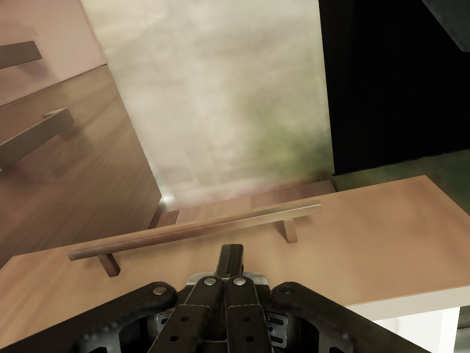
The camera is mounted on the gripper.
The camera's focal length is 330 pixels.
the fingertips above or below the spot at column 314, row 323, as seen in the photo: Above.
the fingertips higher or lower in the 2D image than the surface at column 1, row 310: Higher.
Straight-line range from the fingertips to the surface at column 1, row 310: 25.9 centimetres.
